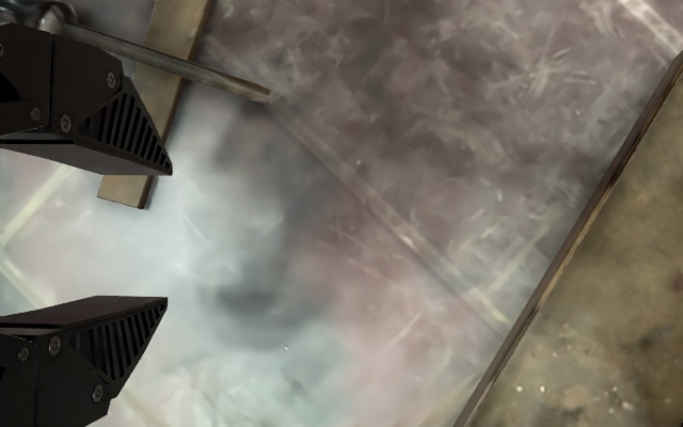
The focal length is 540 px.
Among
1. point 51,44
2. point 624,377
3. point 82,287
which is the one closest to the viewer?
point 51,44

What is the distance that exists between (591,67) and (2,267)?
30.3 cm

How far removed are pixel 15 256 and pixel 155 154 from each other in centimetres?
13.2

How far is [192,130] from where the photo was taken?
0.265 m

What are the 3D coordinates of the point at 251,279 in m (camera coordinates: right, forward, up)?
(-0.044, 0.262, -0.032)

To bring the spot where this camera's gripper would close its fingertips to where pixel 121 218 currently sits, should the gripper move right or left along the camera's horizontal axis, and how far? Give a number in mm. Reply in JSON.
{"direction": "left", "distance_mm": 32}

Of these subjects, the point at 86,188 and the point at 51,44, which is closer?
the point at 51,44

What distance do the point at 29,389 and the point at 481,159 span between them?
204mm

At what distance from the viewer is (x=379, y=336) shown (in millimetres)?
258

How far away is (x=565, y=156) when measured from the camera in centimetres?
25.5

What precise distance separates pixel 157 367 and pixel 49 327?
5.44 inches

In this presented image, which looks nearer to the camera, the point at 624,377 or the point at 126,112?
the point at 126,112

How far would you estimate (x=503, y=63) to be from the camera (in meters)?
0.257

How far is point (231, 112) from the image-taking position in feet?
0.866

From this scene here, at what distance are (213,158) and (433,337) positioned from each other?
0.450 ft

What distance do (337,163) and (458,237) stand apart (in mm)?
68

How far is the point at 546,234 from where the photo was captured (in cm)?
25.5

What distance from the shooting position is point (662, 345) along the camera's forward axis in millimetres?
246

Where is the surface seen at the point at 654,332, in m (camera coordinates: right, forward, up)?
(0.143, 0.246, -0.054)

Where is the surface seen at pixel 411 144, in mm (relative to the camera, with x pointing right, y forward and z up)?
(34, 259, 33)

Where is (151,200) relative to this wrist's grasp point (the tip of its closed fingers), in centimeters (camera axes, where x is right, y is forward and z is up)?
(-1.7, 6.2, 1.5)

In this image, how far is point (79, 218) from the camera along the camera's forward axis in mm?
267

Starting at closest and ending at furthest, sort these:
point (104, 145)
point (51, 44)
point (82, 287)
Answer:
point (51, 44)
point (104, 145)
point (82, 287)

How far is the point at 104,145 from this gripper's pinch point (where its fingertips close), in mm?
58

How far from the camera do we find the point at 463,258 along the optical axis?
0.842 feet

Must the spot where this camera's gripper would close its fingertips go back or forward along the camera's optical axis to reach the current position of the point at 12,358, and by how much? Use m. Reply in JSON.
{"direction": "back", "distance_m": 0.089}

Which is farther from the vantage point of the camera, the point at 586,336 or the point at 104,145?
the point at 586,336
